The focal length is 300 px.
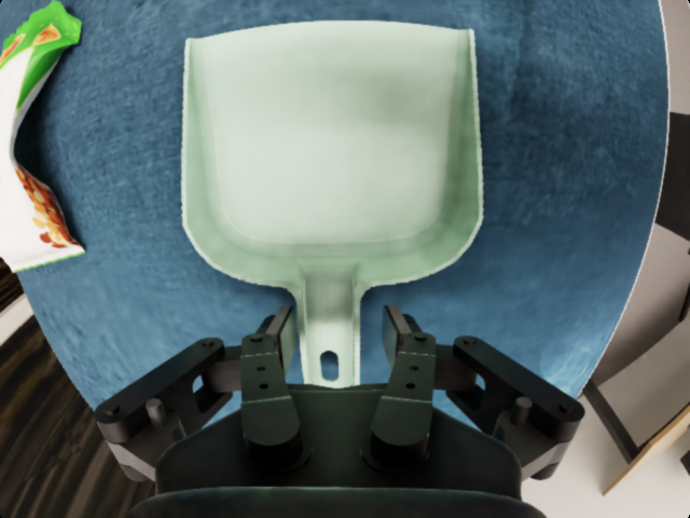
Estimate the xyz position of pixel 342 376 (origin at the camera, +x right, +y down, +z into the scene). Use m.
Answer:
(-0.002, 0.069, 0.165)

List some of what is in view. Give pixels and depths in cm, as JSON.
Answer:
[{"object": "light green dustpan", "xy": [313, 192], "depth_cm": 14.6}]

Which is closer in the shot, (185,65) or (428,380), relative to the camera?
(428,380)

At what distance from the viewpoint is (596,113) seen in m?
0.124

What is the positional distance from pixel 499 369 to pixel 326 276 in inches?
3.72

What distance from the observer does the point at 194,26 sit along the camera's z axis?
107mm

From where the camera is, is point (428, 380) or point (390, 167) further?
point (390, 167)

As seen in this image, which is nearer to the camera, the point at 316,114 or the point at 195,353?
the point at 195,353

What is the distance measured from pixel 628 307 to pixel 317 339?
1.891 m

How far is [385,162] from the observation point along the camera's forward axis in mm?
140

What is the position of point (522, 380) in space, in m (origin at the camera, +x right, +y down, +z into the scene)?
(0.054, 0.037, 0.074)

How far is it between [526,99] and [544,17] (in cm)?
5.8

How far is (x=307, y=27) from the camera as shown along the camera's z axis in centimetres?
11.0

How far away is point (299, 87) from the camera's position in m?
0.124

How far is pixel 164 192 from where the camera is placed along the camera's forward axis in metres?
0.145

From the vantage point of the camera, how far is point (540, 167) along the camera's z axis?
0.141 m

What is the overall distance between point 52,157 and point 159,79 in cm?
11.0

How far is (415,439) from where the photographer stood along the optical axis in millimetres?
48
